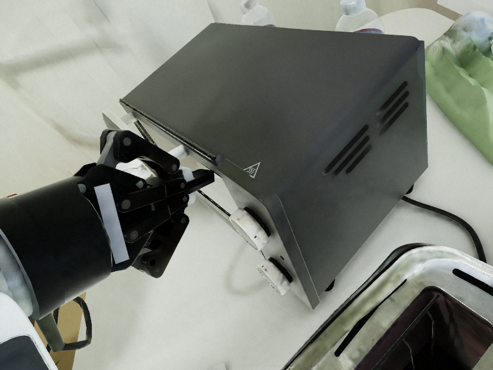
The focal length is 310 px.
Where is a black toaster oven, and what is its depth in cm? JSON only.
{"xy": [333, 112], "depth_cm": 25.8}
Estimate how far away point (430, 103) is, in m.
0.482
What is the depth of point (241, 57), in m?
0.388
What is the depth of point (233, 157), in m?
0.279
